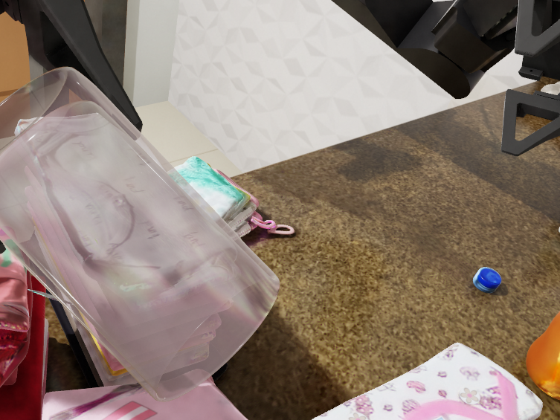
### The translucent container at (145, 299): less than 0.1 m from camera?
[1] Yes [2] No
[2]

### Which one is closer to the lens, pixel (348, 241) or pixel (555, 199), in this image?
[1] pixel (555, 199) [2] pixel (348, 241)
[2]

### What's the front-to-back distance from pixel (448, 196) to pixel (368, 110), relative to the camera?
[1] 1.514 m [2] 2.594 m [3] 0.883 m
[3]

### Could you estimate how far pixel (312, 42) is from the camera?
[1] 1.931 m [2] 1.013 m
[1]

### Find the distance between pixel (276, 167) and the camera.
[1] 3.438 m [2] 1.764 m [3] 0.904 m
[3]

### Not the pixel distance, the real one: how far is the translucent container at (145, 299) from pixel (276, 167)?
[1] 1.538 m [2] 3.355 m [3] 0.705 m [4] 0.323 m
[3]

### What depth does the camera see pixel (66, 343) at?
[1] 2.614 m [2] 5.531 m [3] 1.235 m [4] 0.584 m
[4]

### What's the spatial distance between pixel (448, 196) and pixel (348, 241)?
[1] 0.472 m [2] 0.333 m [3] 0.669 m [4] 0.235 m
[4]

